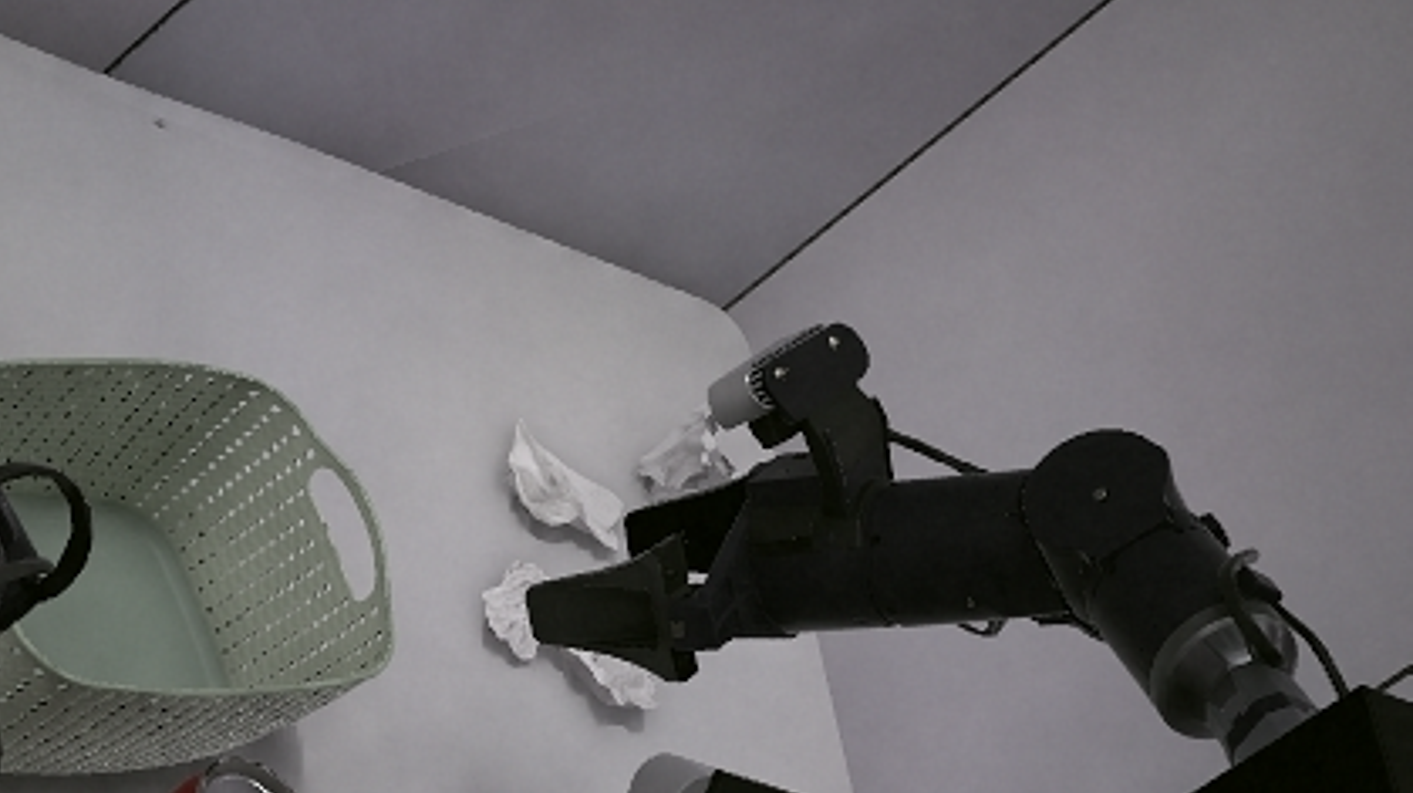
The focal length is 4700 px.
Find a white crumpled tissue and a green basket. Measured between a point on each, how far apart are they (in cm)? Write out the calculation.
White crumpled tissue: at (548, 501), depth ≈ 218.4 cm
Green basket: at (139, 693), depth ≈ 180.1 cm
Gap in the image plane ≈ 17.1 cm
Depth gap = 218.4 - 180.1 = 38.3 cm
Distance = √(gap in the image plane² + depth gap²) = √(17.1² + 38.3²) = 41.9 cm
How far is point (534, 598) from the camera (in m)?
1.859
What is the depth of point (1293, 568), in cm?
207.5
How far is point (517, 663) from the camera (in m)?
2.129
